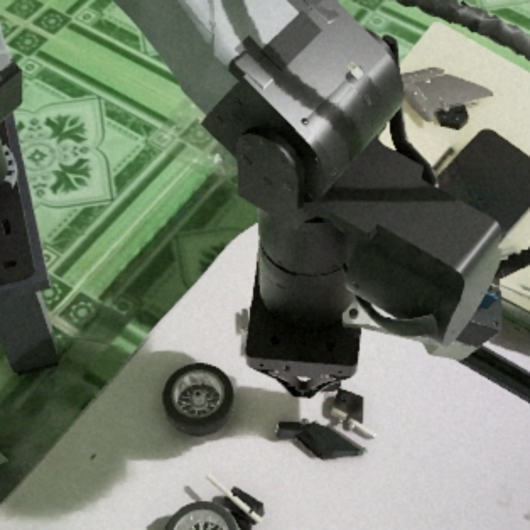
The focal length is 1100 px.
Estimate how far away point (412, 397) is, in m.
0.78
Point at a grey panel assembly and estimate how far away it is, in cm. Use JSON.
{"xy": [441, 90], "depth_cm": 98.1}
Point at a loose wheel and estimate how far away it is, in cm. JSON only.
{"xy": [211, 422], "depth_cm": 74.7}
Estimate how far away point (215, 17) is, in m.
0.48
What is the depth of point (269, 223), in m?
0.56
